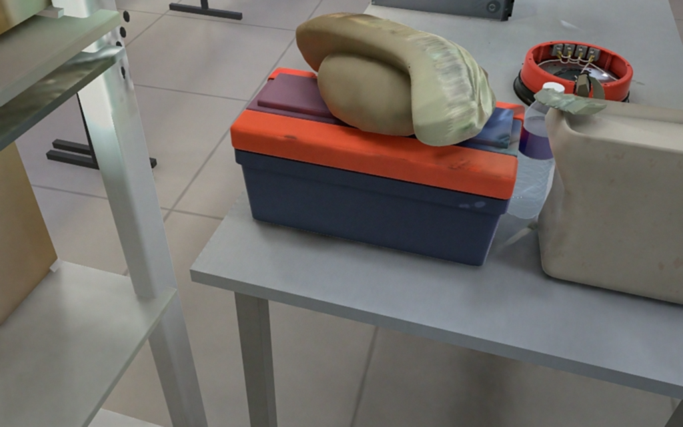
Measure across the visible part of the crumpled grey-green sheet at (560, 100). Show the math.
Actual span ≈ 7.9 cm
Edge pixels: (537, 93), (598, 112)
Span in pixels = √((598 - 537)² + (112 - 93)²) = 64 px
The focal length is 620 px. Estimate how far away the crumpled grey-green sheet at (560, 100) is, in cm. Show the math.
Distance = focal length × actual span / span in pixels = 620 × 7.9 / 64 = 76.5 cm
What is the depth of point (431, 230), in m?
0.89
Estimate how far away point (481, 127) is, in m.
0.81
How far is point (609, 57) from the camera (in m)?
1.34
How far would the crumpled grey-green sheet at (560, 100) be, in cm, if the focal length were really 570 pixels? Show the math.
Distance = focal length × actual span / span in pixels = 570 × 7.9 / 64 = 70.4 cm
